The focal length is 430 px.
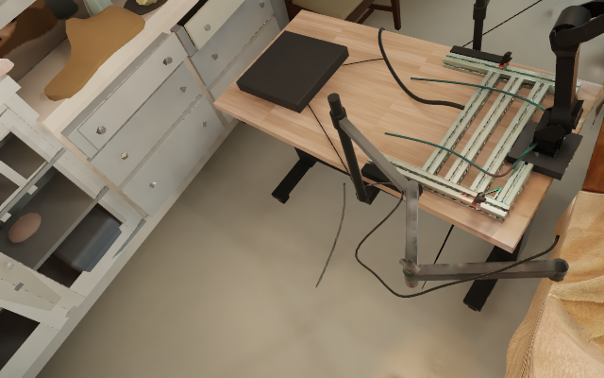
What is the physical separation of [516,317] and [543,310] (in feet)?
2.587

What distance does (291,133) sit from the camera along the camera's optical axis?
1.499m

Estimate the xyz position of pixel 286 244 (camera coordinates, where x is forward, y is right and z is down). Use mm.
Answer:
(2067, -75, 266)

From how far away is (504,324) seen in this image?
1.620 meters

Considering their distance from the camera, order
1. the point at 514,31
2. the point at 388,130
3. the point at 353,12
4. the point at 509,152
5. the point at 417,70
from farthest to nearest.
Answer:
the point at 514,31
the point at 353,12
the point at 417,70
the point at 388,130
the point at 509,152

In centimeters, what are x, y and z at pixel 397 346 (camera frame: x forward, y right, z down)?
(167.9, 37.5, 61.6)

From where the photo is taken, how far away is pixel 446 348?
1.628 metres

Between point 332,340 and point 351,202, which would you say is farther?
point 351,202

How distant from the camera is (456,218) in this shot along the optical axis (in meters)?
1.156

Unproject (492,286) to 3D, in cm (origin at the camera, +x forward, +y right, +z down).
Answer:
(164.0, 72.8, 37.4)

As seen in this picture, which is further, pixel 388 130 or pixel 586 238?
pixel 388 130

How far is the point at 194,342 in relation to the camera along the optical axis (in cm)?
191.5

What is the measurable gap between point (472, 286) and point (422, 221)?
382 mm

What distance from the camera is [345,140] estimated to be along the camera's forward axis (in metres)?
1.088

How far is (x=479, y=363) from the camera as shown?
61.86 inches

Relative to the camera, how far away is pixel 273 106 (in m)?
1.602

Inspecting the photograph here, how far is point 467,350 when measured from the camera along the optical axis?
160.6cm

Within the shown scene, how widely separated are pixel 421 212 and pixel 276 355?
0.901 metres

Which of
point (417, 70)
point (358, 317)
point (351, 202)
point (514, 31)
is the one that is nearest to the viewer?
point (417, 70)

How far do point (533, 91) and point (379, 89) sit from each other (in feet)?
1.563

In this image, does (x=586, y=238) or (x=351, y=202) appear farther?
(x=351, y=202)

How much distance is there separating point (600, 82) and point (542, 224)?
863 millimetres

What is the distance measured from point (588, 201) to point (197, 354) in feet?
5.210
